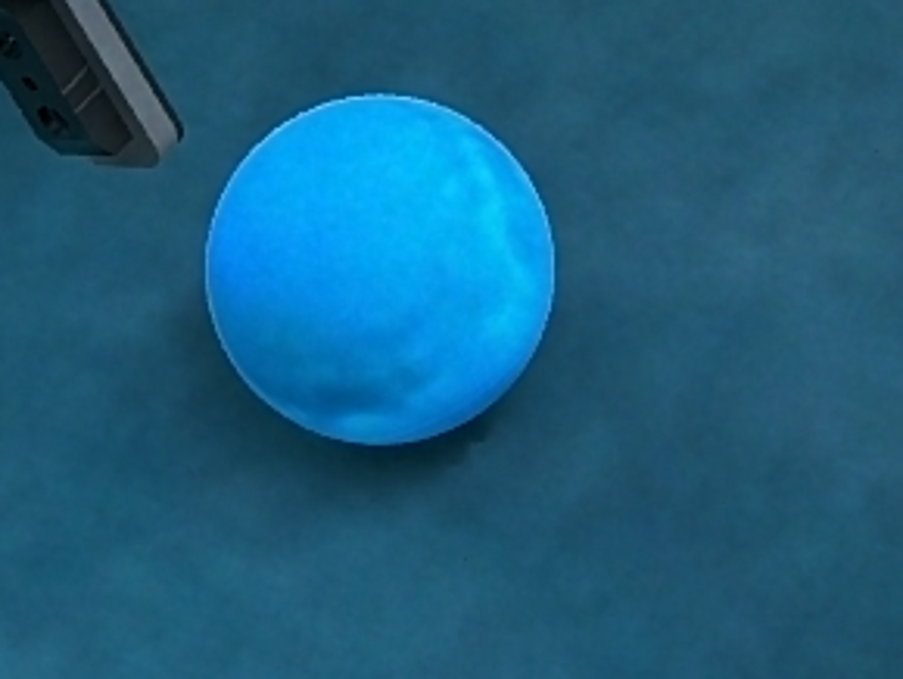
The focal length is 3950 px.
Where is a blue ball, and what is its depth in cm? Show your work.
Position in the image: (406, 207)
Endpoints: (205, 270), (553, 270)
Size in the image = 553 − 205 = 348 px
Actual size ≈ 6.2 cm
Depth = focal length × actual size / size in the image = 3950 × 6.2 / 348 = 70.4 cm
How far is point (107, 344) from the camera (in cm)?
75.2
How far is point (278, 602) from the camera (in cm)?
71.2
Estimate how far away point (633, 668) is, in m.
0.698
